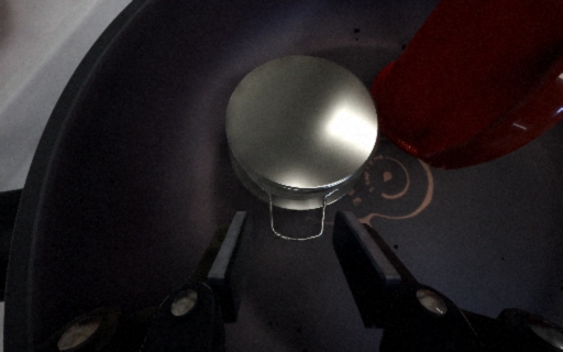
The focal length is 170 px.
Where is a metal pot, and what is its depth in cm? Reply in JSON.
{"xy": [280, 125], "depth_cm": 8.7}
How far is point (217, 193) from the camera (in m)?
0.108
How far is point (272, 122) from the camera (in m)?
0.087
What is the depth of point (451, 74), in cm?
7.4
